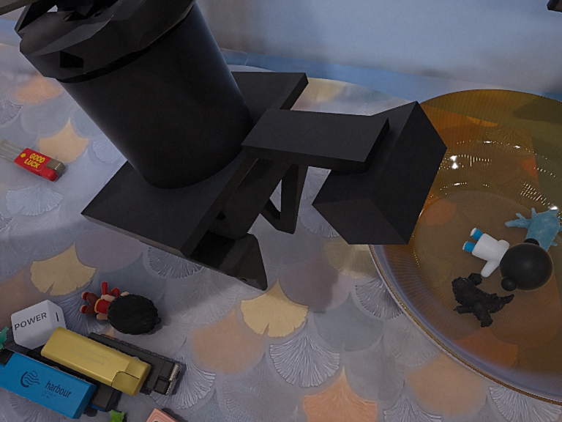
Estimate the camera's range to the spot at <437, 377>. Answer in centimeters. A rough figure will do. 31 cm
Say the depth of the white charger near <47, 314>. Answer in centimeters. A rough figure will do. 31 cm
Roughly how far is the yellow disposable lighter near <113, 373> from the white charger near <47, 314> in the actual scene? Answer in centimeters. A rough figure will do. 7 cm
